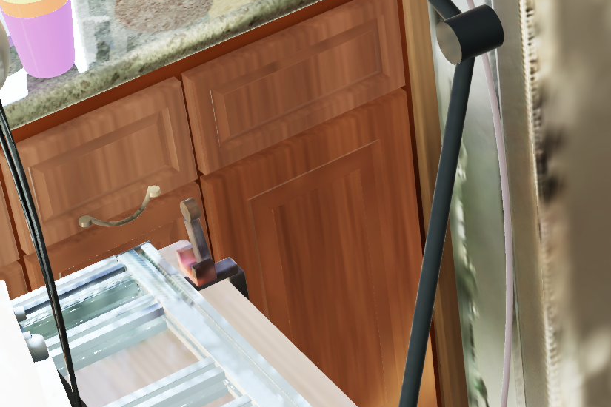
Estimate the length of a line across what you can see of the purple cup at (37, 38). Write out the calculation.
Real size ~ 6.5 cm
Endpoints: (14, 44), (73, 31)
Size in the image = sqrt((73 - 14)**2 + (44 - 31)**2) = 60 px
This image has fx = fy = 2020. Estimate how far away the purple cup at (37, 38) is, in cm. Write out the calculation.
Depth = focal length * real size / size in the image = 2020 * 6.5 / 60 = 218.8 cm
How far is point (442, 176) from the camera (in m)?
1.719
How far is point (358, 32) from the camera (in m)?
2.426
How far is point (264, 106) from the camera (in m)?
2.390
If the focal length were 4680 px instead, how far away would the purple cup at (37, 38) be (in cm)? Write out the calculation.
Depth = focal length * real size / size in the image = 4680 * 6.5 / 60 = 507.0 cm
